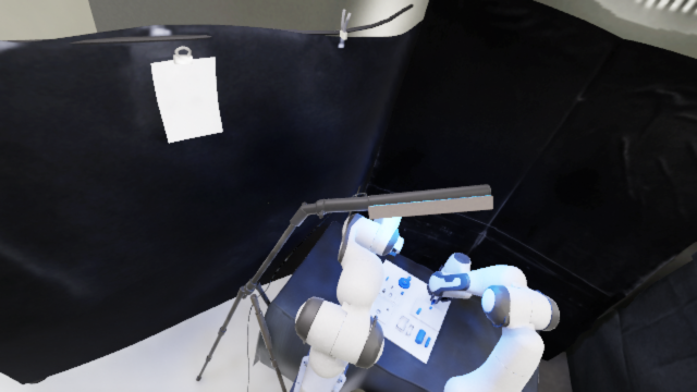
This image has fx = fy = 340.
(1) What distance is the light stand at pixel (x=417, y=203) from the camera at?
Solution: 1.02 m
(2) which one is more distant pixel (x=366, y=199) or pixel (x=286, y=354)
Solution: pixel (x=286, y=354)
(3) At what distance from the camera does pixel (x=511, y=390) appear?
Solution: 0.94 m
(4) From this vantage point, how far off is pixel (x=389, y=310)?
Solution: 1.58 m
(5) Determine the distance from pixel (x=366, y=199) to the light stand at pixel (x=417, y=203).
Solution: 0.16 m
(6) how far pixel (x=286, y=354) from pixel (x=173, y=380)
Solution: 0.86 m
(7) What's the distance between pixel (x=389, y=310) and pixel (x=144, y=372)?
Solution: 1.41 m
